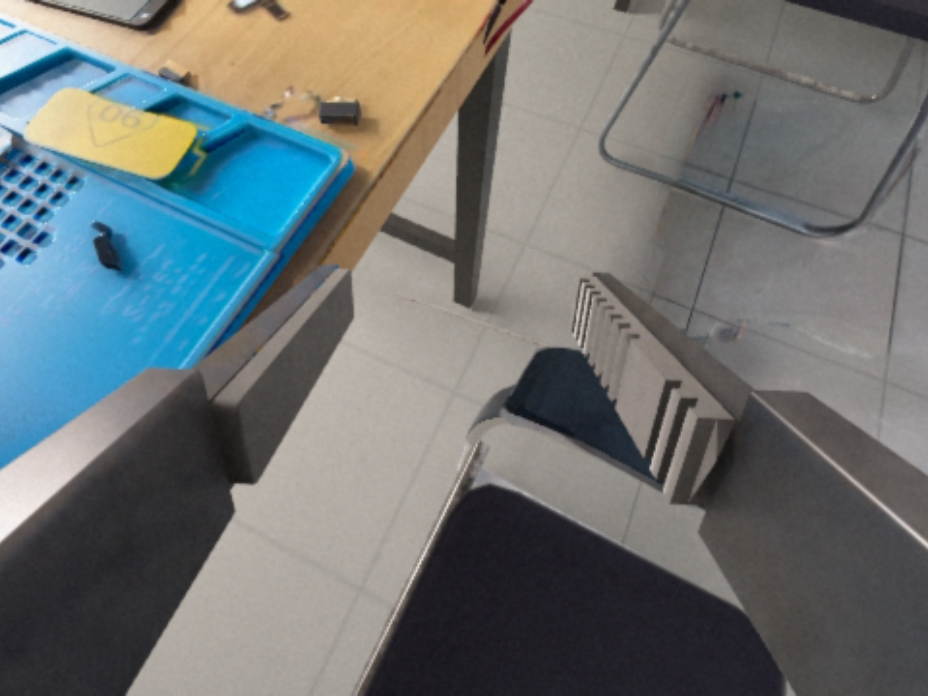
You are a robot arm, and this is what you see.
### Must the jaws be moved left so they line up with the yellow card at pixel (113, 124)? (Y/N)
Y

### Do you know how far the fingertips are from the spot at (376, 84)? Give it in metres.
0.141 m in a straight line.

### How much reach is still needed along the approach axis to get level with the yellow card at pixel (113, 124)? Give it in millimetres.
Around 93 mm to go.

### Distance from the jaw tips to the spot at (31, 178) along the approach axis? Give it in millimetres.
Roughly 82 mm ahead of the tips.

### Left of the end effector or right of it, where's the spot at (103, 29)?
For the spot at (103, 29), it's left.

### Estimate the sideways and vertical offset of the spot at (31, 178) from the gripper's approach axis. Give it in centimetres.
You'd move 16.5 cm left and 1.8 cm up.

